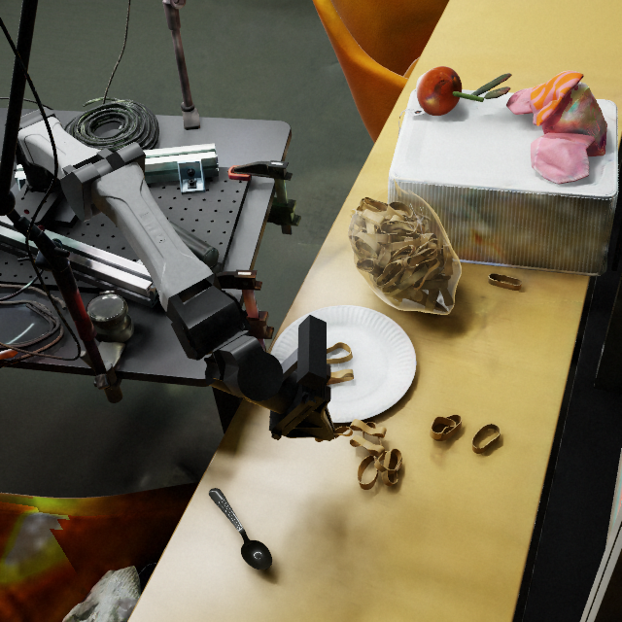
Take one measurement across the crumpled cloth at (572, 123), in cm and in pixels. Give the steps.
Physical size: about 11.8 cm
Opposite edges: (531, 141), (602, 112)
Apparent size = sqrt((602 - 531)^2 + (141 - 112)^2) = 77 px
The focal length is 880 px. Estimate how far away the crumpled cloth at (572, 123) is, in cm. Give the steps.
Distance = focal length * physical size / apparent size = 880 * 11.8 / 77 = 134.9 cm
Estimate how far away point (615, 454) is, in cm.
184.6
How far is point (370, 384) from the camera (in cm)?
134.6
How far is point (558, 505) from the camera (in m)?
1.77
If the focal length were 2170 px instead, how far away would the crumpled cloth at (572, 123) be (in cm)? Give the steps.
Distance = focal length * physical size / apparent size = 2170 * 11.8 / 77 = 332.5 cm
